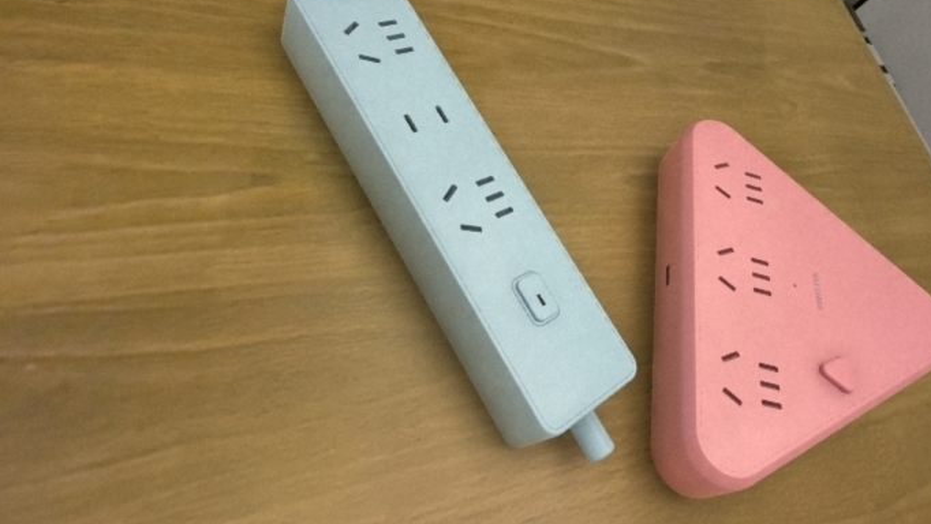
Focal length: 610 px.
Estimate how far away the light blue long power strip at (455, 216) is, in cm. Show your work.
True span ≈ 4.9 cm
Endpoints: (397, 250), (521, 179)
Span in pixels = √((521 - 397)² + (250 - 179)²) = 143 px
Distance from the camera = focal length × true span / span in pixels = 610 × 4.9 / 143 = 20.9 cm
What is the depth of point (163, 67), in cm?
20.7
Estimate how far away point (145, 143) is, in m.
0.192
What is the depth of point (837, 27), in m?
0.445
